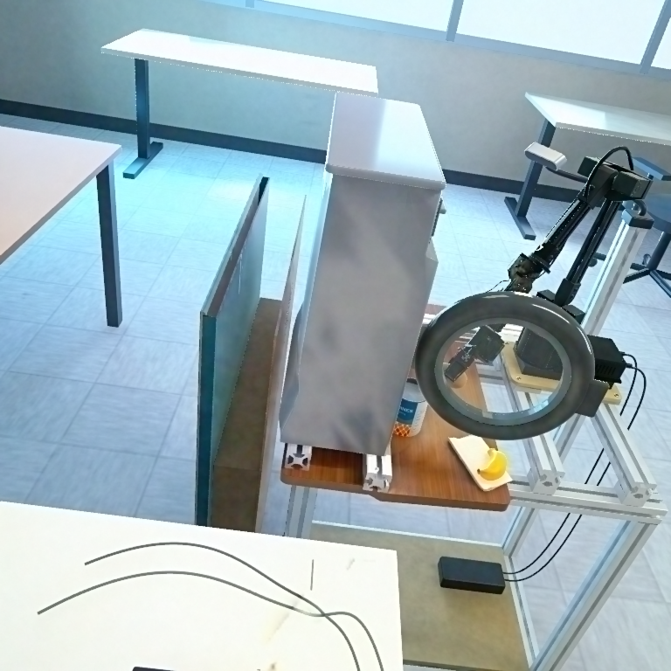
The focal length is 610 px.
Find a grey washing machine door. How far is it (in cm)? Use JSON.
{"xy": [461, 370], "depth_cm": 89.7}
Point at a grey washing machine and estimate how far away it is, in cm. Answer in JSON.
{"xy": [348, 379], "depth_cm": 87.0}
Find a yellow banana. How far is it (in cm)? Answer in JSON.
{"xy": [494, 472], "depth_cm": 97.9}
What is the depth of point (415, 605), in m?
1.466
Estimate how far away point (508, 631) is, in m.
1.446
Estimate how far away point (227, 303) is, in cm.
105.4
